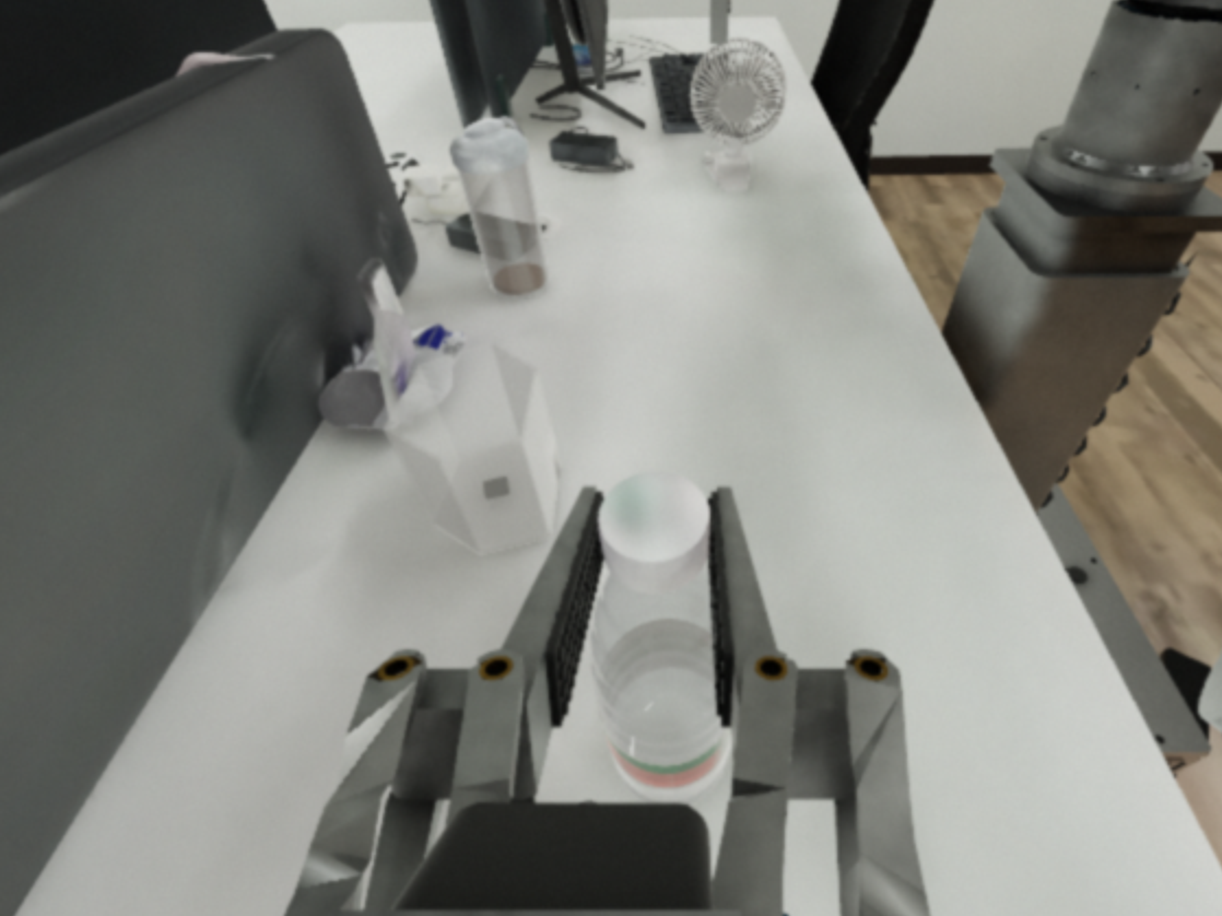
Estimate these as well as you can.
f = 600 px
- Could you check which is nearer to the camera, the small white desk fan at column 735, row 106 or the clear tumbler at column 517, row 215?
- the clear tumbler
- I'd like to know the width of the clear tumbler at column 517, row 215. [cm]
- about 6.6 centimeters
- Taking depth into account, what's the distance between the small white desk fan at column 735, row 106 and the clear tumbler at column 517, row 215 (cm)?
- about 38.6 centimeters
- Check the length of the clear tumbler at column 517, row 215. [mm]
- about 137 millimeters
